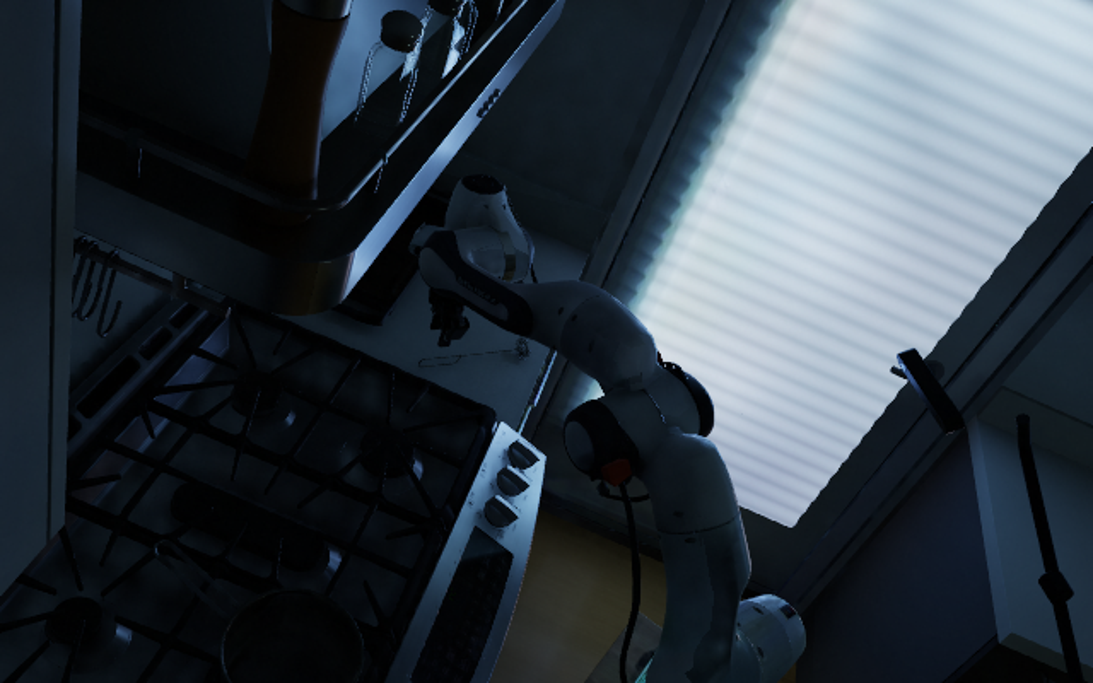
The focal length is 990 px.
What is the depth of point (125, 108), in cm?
72.9
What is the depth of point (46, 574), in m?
1.336
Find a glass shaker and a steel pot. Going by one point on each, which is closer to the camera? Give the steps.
Glass shaker: at (388, 75), depth ≈ 77.6 cm
Steel pot: at (301, 622), depth ≈ 127.4 cm
Depths: 77.6 < 127.4
Closer to the camera: glass shaker
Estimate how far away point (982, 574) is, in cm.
201.3
